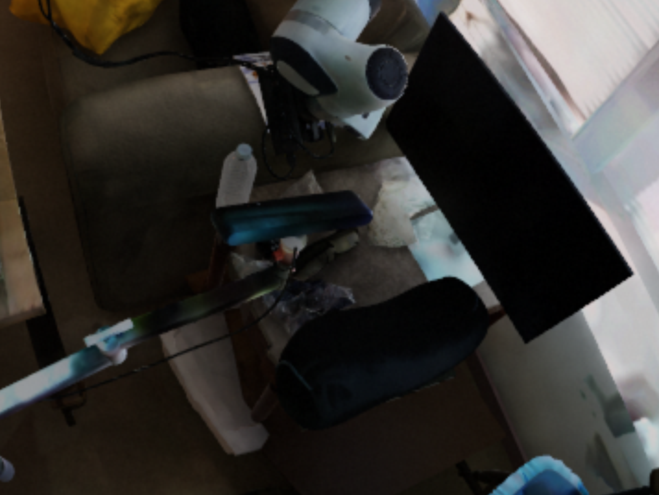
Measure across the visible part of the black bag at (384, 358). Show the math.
Actual span ≈ 17.0 cm
Edge pixels: (360, 306), (401, 394)
Span in pixels = √((401 − 360)² + (394 − 306)²) = 97 px
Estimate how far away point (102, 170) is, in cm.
104.7
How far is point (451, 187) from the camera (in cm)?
120.2
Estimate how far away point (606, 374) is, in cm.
141.0
